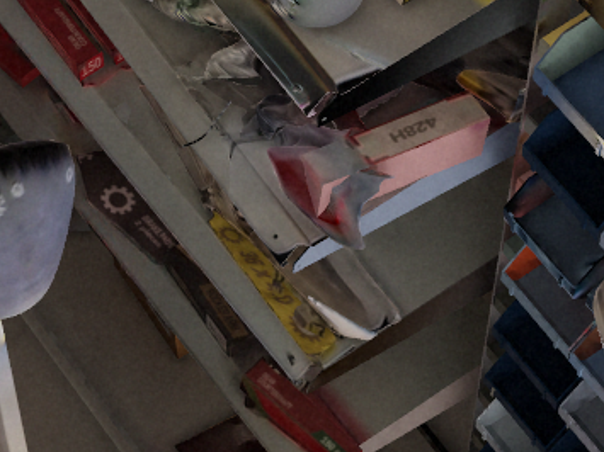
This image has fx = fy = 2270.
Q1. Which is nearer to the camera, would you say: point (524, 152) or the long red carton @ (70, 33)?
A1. Point (524, 152).

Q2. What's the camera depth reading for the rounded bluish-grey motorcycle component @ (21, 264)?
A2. It's roughly 1.53 metres from the lens.

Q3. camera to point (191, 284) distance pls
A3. Looks like 2.79 metres.

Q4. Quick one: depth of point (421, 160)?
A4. Maybe 2.19 metres.

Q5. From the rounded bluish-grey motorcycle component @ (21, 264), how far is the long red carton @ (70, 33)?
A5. About 1.10 metres, straight-line.

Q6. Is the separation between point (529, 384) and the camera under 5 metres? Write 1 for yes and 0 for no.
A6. 1

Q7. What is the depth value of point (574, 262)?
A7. The camera is 2.17 metres from point (574, 262).

